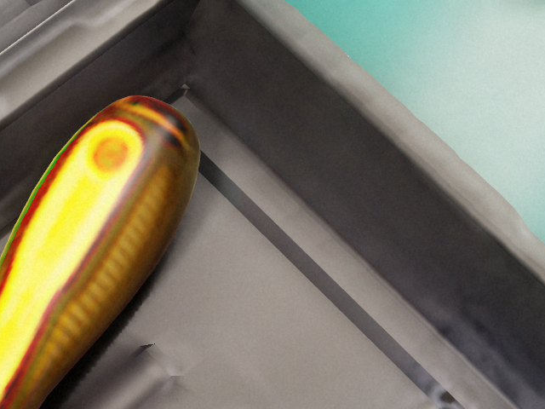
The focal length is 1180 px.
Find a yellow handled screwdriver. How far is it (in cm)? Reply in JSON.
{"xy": [29, 301], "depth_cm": 25.9}
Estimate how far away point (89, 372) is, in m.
0.284
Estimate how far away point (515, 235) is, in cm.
26.6
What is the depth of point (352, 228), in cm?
29.5
